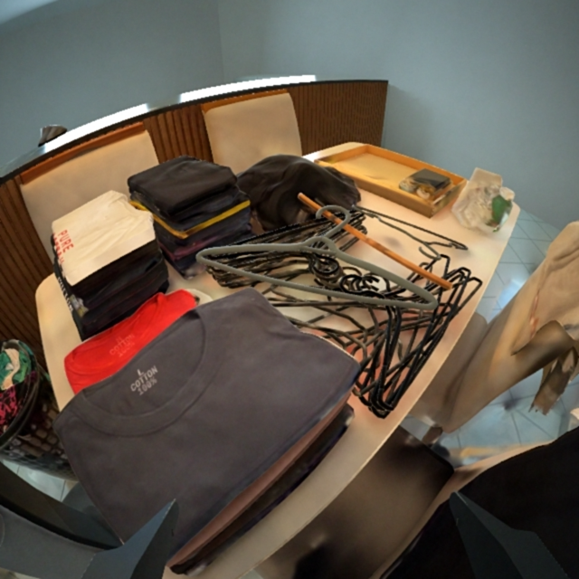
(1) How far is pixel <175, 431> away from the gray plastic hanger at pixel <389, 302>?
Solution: approx. 341 millimetres
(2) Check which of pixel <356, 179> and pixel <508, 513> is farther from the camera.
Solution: pixel <356, 179>
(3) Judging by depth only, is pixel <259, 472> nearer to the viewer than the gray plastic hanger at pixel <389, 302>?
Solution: yes
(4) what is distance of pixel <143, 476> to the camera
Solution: approx. 204 millimetres
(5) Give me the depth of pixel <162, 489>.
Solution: approx. 197 millimetres
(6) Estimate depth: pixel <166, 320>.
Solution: approx. 483 millimetres
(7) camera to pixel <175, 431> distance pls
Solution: approx. 236 millimetres
